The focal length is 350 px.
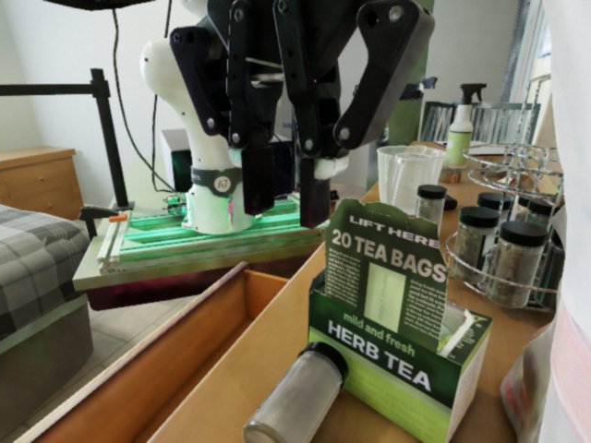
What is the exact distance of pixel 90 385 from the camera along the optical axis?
45.6cm

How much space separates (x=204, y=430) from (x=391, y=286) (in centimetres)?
18.3

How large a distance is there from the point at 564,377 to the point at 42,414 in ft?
5.602

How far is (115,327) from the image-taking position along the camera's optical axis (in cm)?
176.0

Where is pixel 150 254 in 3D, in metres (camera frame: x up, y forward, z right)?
(-0.067, 0.720, -0.296)

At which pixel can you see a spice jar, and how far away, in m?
(290,424), 0.232 m

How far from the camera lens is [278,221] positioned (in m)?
0.864

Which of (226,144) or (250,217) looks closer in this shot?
(226,144)

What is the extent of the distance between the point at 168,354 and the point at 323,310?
1.250ft

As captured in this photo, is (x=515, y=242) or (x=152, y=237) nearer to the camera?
(x=515, y=242)

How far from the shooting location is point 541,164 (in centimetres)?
37.1

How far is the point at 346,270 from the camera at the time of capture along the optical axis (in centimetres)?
27.1

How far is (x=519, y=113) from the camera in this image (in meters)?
1.678

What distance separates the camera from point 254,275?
74.2cm

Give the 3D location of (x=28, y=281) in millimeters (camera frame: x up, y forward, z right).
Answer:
(-191, 1135, -859)

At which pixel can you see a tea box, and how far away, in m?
[372, 274], 0.254 m

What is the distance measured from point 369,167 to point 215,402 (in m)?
1.875

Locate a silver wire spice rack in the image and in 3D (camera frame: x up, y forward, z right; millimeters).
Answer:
(558,197), at (23, 327, 250)

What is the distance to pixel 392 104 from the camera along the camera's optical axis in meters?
0.157

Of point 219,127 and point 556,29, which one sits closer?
point 556,29
